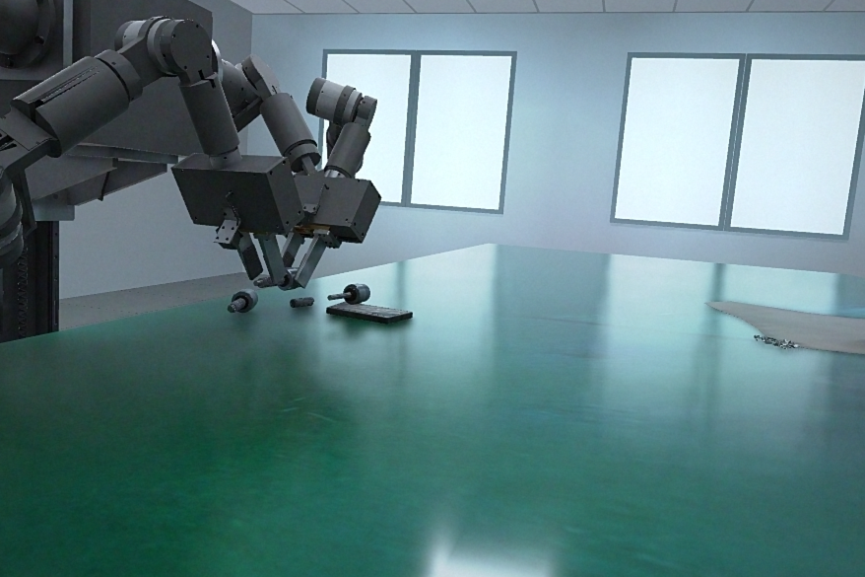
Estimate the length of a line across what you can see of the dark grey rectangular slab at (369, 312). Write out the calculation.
Physical size ≈ 11.9 cm
Edge pixels: (329, 306), (407, 319)
Size in pixels = sqrt((407 - 329)^2 + (319 - 306)^2) = 79 px
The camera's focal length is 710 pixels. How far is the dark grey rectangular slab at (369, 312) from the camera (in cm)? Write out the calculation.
Depth = focal length * physical size / size in pixels = 710 * 11.9 / 79 = 106.9 cm
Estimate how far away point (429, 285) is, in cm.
151.3
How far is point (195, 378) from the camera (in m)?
0.656
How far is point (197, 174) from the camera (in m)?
0.879
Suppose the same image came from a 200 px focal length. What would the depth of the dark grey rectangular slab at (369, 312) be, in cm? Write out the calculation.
Depth = focal length * physical size / size in pixels = 200 * 11.9 / 79 = 30.1 cm
